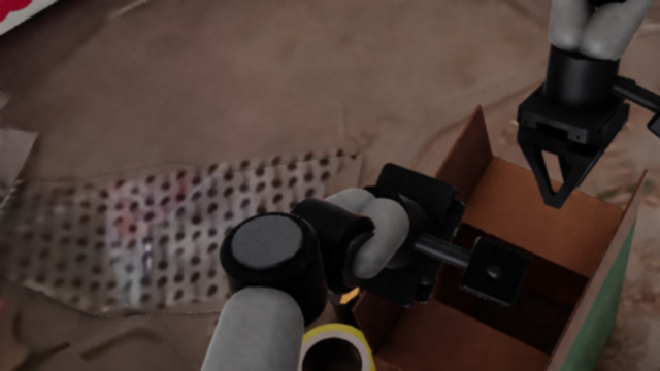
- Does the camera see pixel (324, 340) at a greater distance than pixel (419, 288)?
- yep
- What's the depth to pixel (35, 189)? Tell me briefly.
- I'd estimate 1424 millimetres.
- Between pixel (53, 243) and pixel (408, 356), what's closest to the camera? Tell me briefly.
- pixel (408, 356)
